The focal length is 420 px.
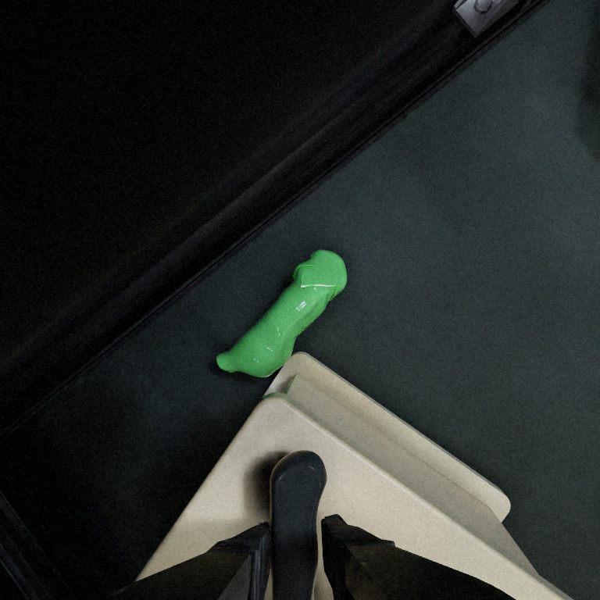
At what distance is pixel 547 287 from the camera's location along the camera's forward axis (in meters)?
0.24

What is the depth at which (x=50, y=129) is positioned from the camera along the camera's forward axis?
0.11 meters

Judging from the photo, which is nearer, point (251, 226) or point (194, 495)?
point (194, 495)

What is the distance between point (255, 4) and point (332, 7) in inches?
1.61

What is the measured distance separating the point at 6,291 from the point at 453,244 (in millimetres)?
225

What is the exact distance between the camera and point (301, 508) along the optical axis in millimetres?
118

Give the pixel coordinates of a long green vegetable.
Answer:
(283, 314)

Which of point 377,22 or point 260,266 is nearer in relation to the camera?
point 377,22

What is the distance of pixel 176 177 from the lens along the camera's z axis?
183 millimetres

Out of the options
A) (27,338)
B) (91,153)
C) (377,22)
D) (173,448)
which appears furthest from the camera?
(173,448)

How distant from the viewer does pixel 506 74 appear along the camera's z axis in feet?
0.79

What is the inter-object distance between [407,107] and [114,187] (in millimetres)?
171

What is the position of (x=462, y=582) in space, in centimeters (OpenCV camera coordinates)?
(2.9, 5.1, 7.4)

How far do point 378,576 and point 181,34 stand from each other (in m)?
0.14

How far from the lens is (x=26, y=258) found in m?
0.16

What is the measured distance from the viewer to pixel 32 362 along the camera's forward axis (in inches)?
10.78

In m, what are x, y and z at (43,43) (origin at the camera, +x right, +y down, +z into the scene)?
(-0.057, -0.057, 0.093)

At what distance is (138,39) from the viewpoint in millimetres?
109
